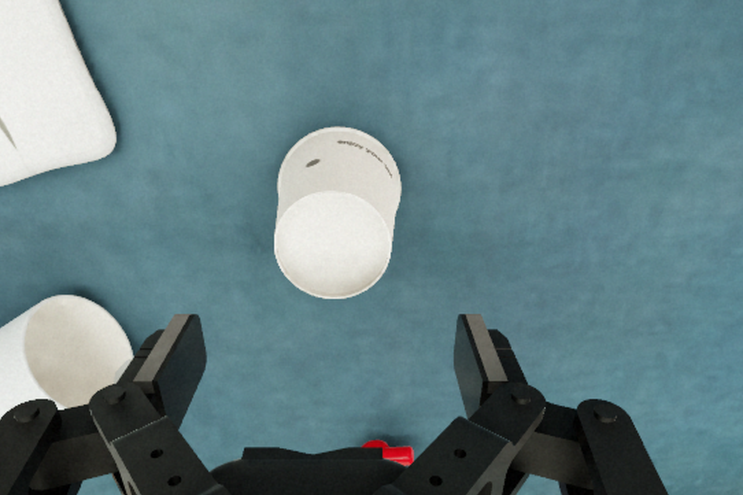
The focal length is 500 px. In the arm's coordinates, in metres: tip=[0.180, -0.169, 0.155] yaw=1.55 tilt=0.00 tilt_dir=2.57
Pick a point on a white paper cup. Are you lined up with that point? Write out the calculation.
White paper cup: at (313, 250)
Spot straight below the gripper: (337, 249)
Offset right in the picture ≈ -0.012 m
Offset up in the picture ≈ 0.000 m
Picture right, in the arm's axes = (cos(yaw), sin(yaw)) = (cos(1.55), sin(1.55)) = (0.021, 1.000)
Picture up, in the arm's axes = (-sin(yaw), cos(yaw)) = (-1.000, 0.021)
Move = offset right · picture right + offset up · picture up = -0.012 · (0.021, 1.000) + 0.000 · (-1.000, 0.021) = (0.000, -0.012) m
Goal = tip + move = (0.180, -0.169) + (0.000, -0.012) = (0.180, -0.181) m
Length of the move = √(0.000² + (-0.012)²) = 0.012 m
Lined up (within 0.02 m)? 0.012 < 0.02, so yes
